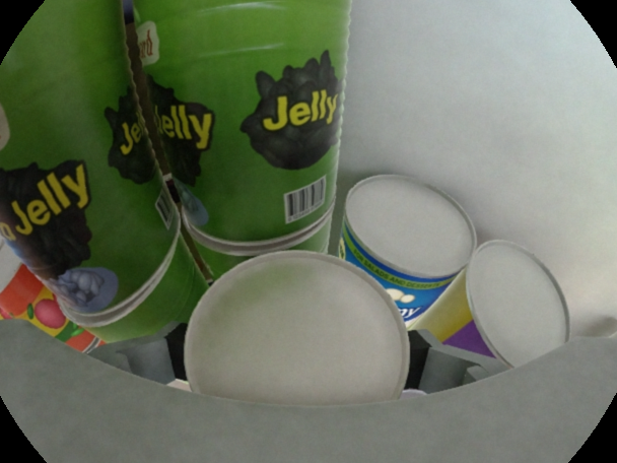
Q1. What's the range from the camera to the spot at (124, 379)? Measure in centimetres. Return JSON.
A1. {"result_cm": 3.2}

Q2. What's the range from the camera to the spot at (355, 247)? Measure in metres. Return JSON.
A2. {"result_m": 0.109}

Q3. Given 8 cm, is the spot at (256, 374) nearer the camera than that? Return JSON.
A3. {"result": true}

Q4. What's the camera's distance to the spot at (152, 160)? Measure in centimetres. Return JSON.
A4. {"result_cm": 8.1}

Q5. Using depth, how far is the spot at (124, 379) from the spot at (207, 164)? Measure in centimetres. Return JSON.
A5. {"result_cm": 6.6}

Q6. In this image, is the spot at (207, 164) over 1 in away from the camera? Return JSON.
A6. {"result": true}

